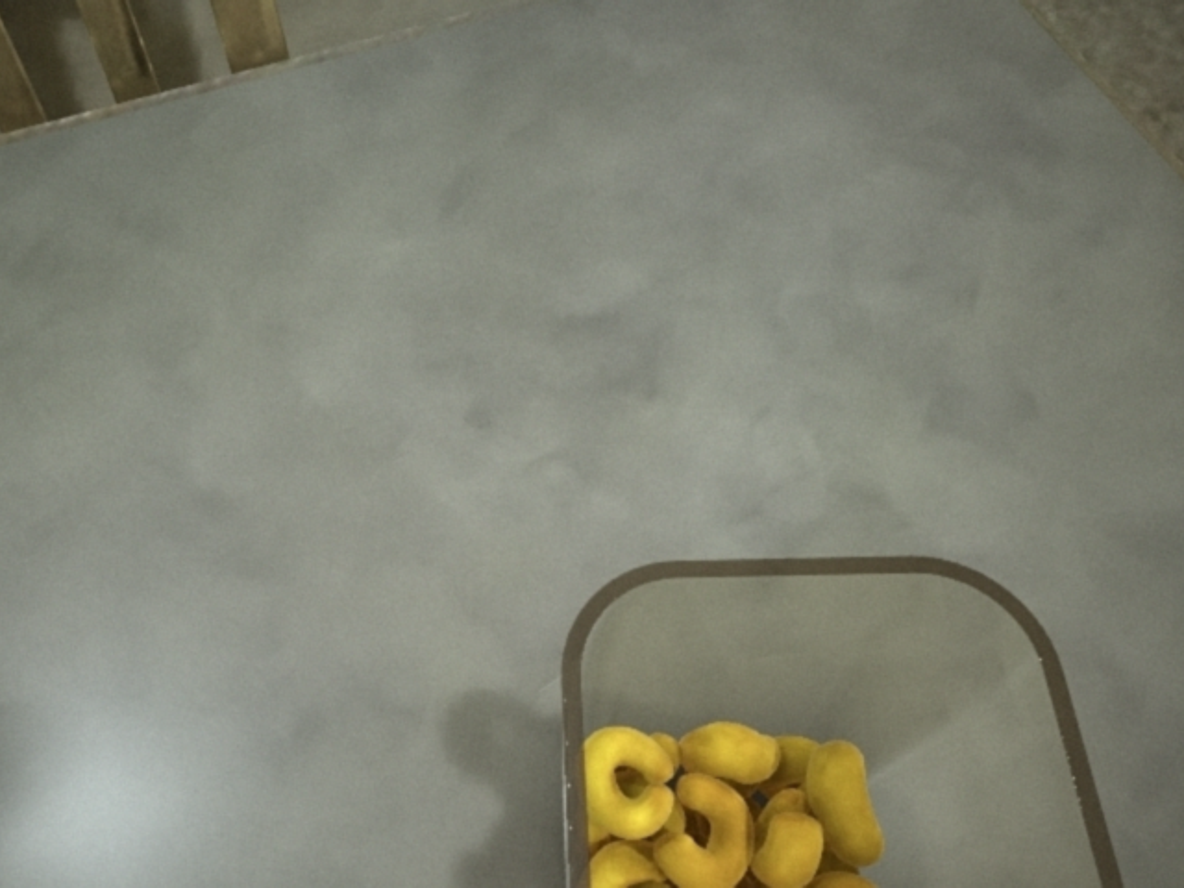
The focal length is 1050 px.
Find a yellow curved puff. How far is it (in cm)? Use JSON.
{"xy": [611, 805], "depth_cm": 29.4}
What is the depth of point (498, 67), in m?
0.523
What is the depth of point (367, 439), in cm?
42.1
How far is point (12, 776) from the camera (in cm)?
36.0
